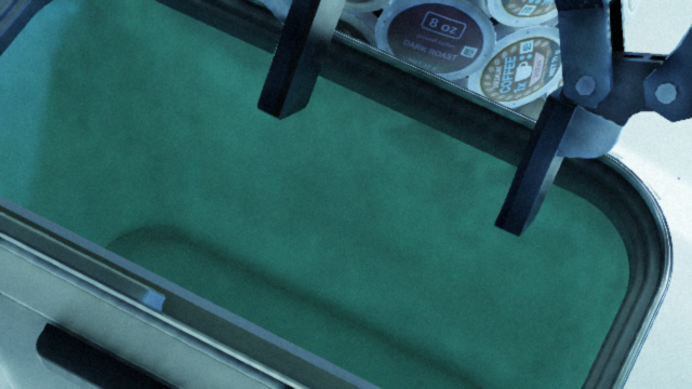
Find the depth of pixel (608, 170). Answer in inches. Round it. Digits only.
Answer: 17
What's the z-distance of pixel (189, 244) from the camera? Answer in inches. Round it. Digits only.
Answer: 25
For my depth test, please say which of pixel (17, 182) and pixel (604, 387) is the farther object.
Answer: pixel (17, 182)
